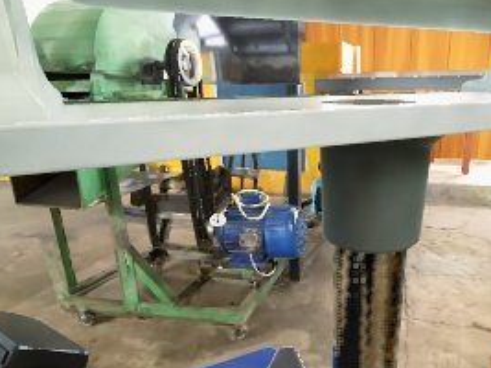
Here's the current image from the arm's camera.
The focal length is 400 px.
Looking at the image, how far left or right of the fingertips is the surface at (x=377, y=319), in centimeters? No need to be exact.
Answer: 4 cm right, roughly.
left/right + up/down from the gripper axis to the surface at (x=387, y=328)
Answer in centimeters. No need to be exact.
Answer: It's 5 cm right and 5 cm down.
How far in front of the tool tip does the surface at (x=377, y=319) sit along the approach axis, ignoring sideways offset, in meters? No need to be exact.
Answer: The surface at (x=377, y=319) is 0.07 m ahead.
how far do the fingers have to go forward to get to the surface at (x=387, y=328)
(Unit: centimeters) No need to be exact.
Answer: Approx. 7 cm.
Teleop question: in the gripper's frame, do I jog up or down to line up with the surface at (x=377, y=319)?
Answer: Go down.
